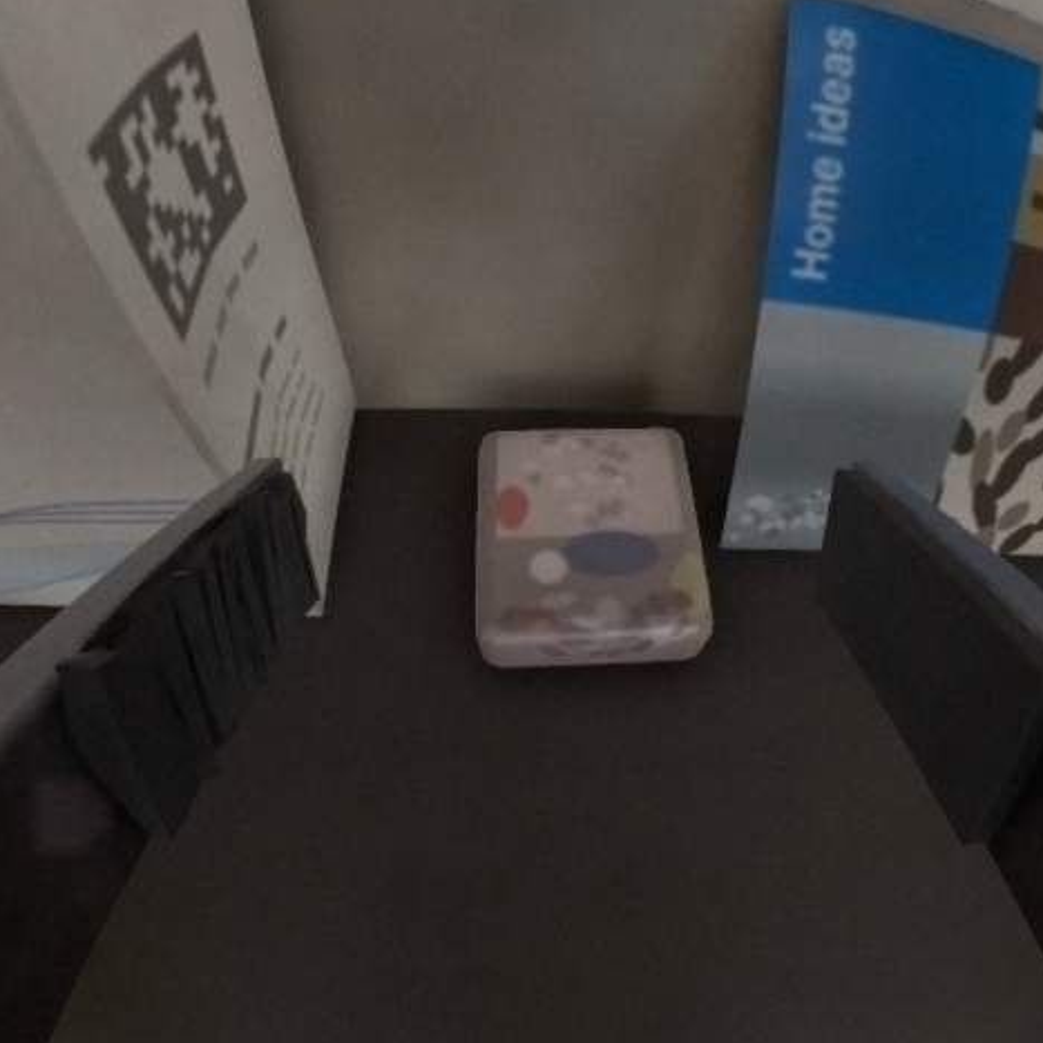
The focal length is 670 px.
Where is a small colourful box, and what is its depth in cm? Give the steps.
Position in the image: (606, 539)
Edge pixels: (476, 550), (701, 542)
Span in pixels = √((701 - 476)² + (550 - 542)²) = 225 px
True span ≈ 5.3 cm
Depth = focal length × true span / span in pixels = 670 × 5.3 / 225 = 15.8 cm
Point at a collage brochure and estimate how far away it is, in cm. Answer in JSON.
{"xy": [1010, 240], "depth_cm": 11.7}
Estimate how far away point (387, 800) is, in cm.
14.5
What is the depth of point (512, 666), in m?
0.158
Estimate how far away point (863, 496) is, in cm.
7.3
